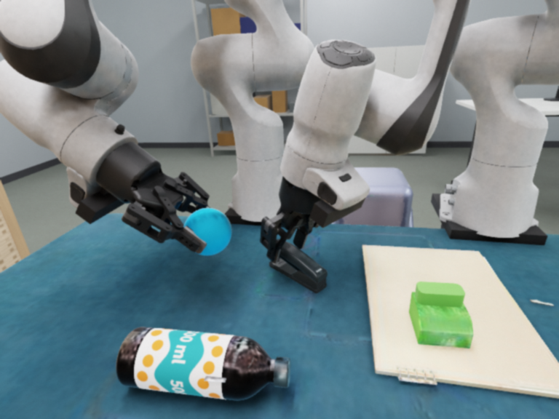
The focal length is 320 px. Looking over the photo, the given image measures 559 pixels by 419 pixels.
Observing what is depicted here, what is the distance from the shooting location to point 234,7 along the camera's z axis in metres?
0.613

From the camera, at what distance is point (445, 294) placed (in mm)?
420

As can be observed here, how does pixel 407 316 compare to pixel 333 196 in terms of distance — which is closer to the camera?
pixel 333 196

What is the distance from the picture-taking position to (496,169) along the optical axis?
0.606m

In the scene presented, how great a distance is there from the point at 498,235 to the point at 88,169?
0.717 m

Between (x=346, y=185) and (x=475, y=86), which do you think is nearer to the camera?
(x=346, y=185)

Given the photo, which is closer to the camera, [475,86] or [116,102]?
[116,102]

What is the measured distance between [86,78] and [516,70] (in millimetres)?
650

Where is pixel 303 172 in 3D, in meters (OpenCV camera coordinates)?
(0.033, -0.050, 0.431)

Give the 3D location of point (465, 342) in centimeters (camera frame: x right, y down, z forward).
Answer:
(23.3, 16.7, 40.5)

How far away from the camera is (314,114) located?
385mm

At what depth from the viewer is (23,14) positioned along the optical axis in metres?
0.310

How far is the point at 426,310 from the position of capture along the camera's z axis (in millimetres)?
422

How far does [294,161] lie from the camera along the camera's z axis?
432 millimetres

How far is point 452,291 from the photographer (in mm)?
424

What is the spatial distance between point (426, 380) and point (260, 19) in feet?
2.051

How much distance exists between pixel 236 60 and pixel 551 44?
0.517 metres
